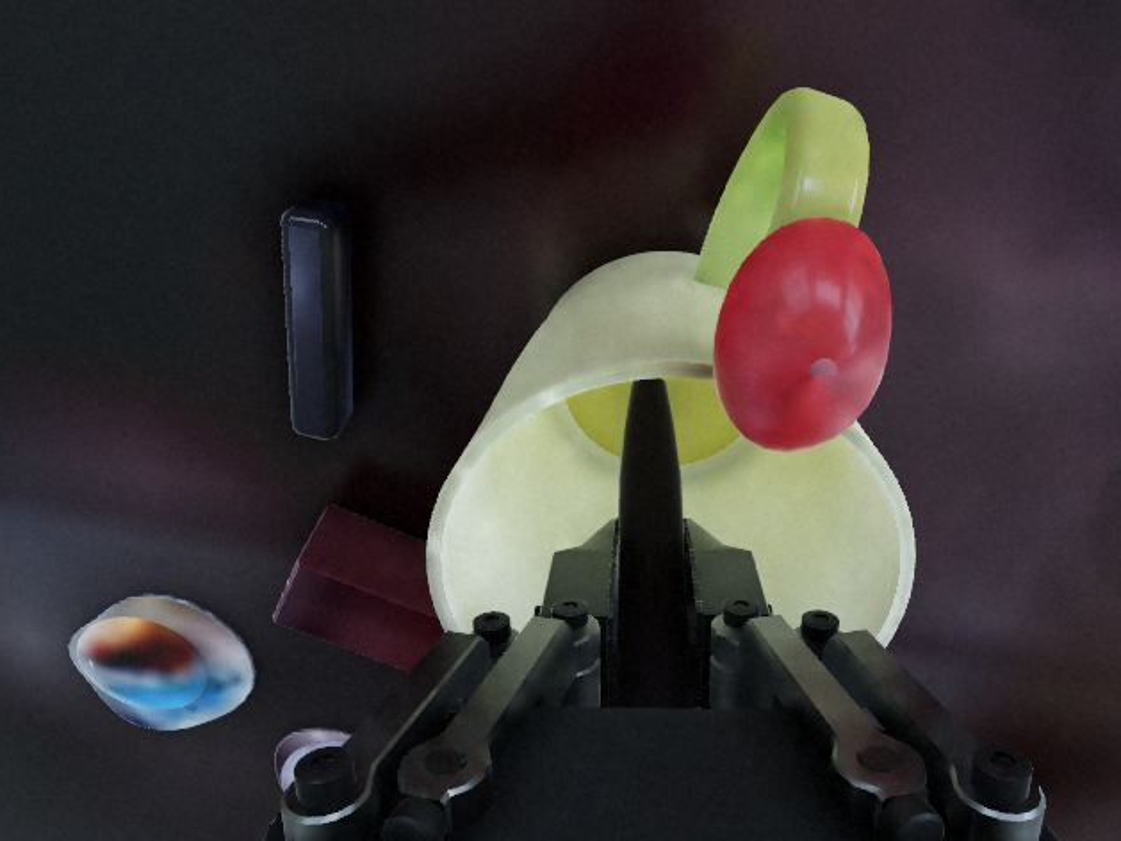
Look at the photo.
(1) Tell me the width of the black eraser @ (325, 382) in the real world.
Solution: 16 mm
(2) Camera distance of the blue orange rounded disc @ (173, 638)?
Solution: 298 mm
(3) From the image, estimate how long the black eraser @ (325, 382) really is.
Solution: 65 mm
